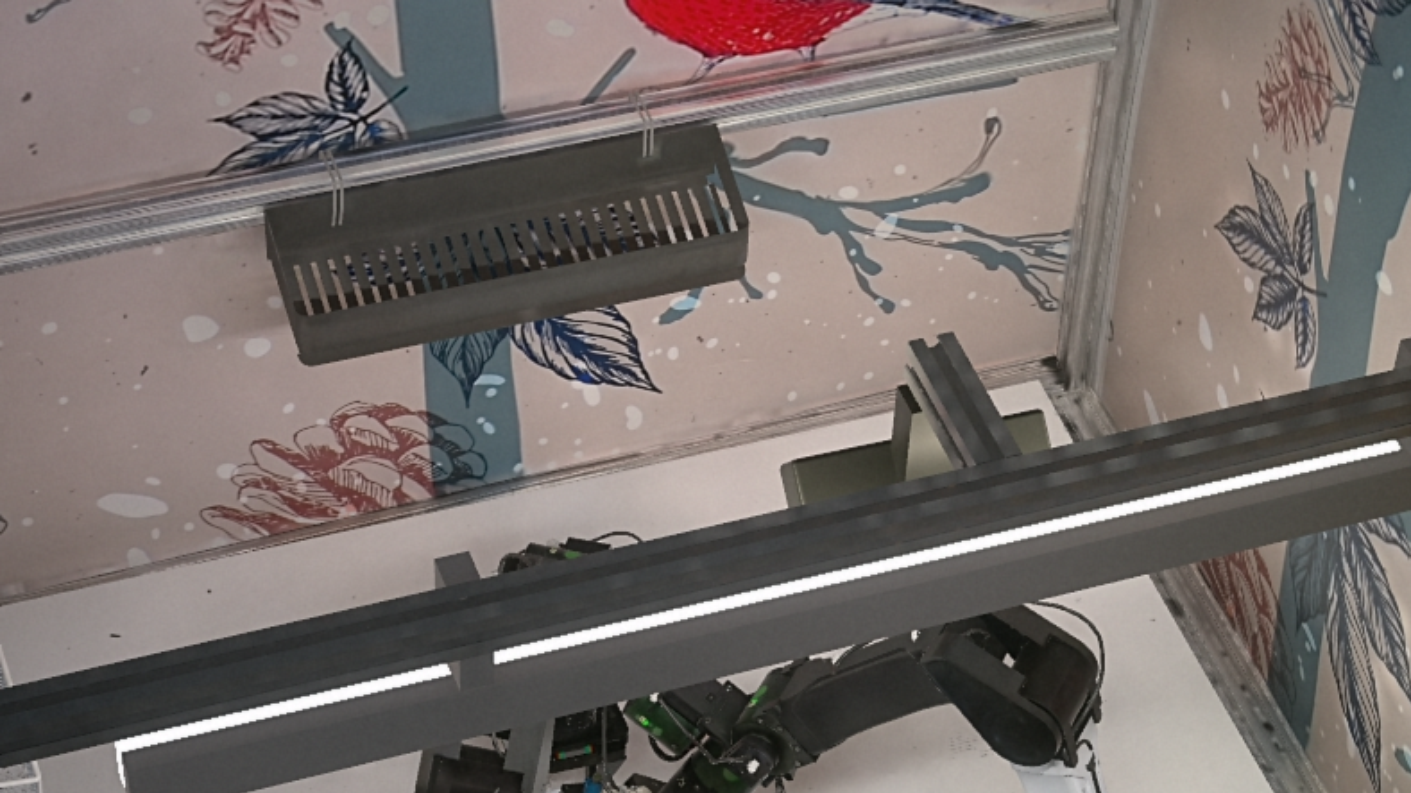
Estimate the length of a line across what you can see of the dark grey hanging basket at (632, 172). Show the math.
Actual span ≈ 40.7 cm
Edges: (272, 267), (733, 173)
Span in the image = √((733 - 272)² + (267 - 173)²) = 470 px
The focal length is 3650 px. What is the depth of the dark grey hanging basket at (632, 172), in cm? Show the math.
Depth = focal length × actual span / span in the image = 3650 × 40.7 / 470 = 316.1 cm
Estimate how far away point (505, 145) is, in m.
3.110
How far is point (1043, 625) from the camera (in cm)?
281.4
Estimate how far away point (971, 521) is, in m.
2.078
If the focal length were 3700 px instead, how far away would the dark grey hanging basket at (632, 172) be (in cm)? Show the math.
Depth = focal length × actual span / span in the image = 3700 × 40.7 / 470 = 320.4 cm
